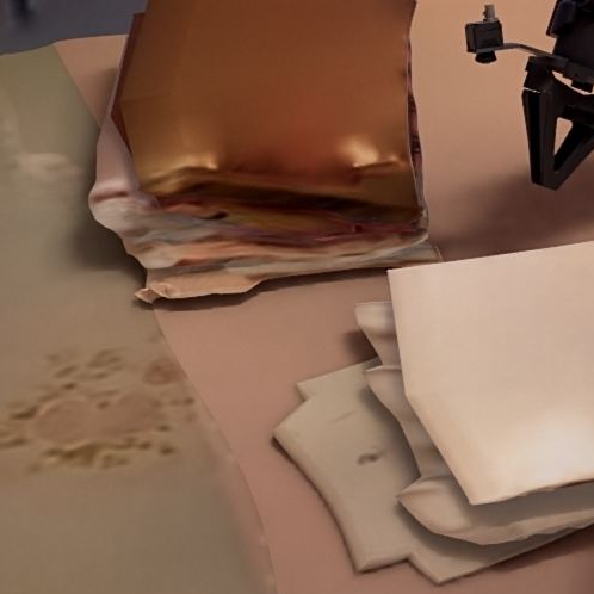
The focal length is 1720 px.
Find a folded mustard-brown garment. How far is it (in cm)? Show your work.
Pixel: (248, 211)
Opposite edges: (158, 202), (372, 233)
Size in pixels = sqrt((372 - 158)^2 + (233 - 202)^2) = 216 px
Physical size ≈ 19.0 cm
Distance from the camera = focal length * physical size / size in pixels = 1720 * 19.0 / 216 = 151.3 cm
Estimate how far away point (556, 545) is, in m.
1.35
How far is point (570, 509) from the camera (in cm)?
132.9
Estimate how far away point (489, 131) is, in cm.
169.4
